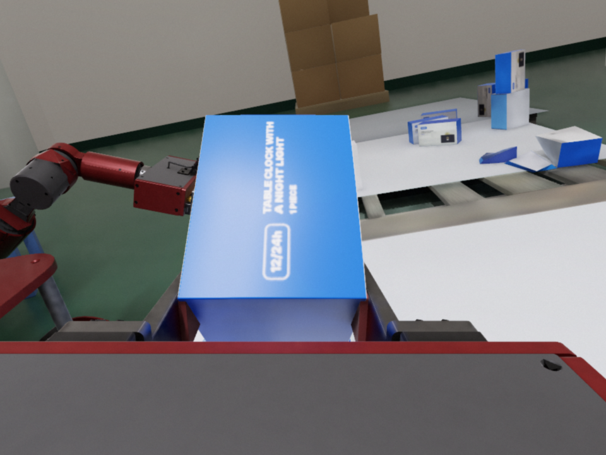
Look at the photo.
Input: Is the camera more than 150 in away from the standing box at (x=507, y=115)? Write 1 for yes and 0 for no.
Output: 0
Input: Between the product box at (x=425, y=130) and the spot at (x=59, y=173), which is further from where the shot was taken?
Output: The product box at (x=425, y=130)
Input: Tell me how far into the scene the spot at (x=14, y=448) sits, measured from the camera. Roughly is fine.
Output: About 3 in
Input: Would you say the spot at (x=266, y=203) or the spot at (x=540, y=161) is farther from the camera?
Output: The spot at (x=540, y=161)
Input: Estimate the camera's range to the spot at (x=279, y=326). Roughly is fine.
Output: About 7 in
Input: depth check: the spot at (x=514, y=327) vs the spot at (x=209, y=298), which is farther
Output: The spot at (x=514, y=327)
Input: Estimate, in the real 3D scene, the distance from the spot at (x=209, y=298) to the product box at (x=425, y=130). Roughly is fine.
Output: About 69 in
